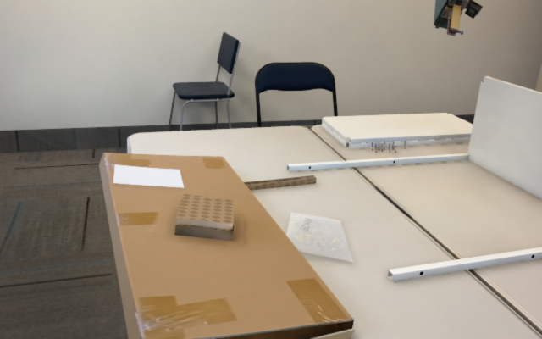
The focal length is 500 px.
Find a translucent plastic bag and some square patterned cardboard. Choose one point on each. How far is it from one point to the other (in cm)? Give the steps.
Translucent plastic bag: at (336, 246), depth ≈ 95.4 cm
Square patterned cardboard: at (223, 217), depth ≈ 89.3 cm
Offset across the image ≈ 21.8 cm
Depth offset = 95.4 − 89.3 = 6.1 cm
Distance = √(offset across the image² + depth offset²) = √(21.8² + 6.1²) = 22.6 cm
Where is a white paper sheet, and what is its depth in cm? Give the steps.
Pixel: (151, 174)
Edge pixels: (114, 173), (181, 179)
Size in pixels = √((181 − 114)² + (179 − 173)²) = 67 px
Real size ≈ 14.5 cm
Depth = focal length × real size / size in pixels = 500 × 14.5 / 67 = 108.2 cm
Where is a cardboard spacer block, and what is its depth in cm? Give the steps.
Pixel: (226, 236)
Edge pixels: (175, 231), (232, 232)
Size in pixels = √((232 − 175)² + (232 − 231)²) = 57 px
Real size ≈ 10.0 cm
Depth = focal length × real size / size in pixels = 500 × 10.0 / 57 = 87.7 cm
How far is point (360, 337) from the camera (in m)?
0.74
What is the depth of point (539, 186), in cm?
123.9
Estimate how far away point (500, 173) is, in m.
1.36
